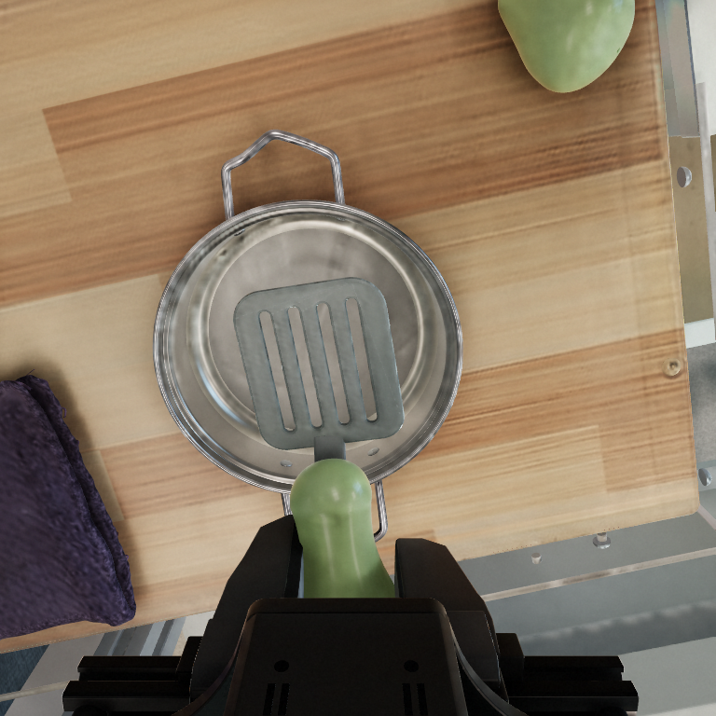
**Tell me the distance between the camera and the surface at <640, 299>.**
Depth: 9.5 inches.

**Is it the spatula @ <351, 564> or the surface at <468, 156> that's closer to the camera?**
Should be the spatula @ <351, 564>.

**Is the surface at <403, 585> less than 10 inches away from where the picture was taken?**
Yes.

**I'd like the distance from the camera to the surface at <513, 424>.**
About 10.0 inches from the camera.

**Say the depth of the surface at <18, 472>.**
The surface at <18, 472> sits about 9.7 inches away.

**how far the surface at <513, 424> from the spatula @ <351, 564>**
Approximately 4.9 inches.

